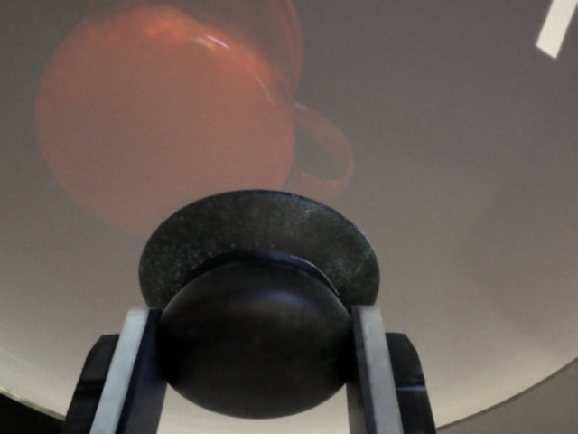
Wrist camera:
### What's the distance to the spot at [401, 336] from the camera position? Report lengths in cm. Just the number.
12.0

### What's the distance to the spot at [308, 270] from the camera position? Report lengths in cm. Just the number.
12.6

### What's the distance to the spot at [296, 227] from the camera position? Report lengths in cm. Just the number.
12.4

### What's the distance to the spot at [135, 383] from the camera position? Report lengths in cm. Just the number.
10.6

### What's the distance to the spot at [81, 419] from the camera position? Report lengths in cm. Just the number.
10.5

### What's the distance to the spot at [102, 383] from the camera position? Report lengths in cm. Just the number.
11.1

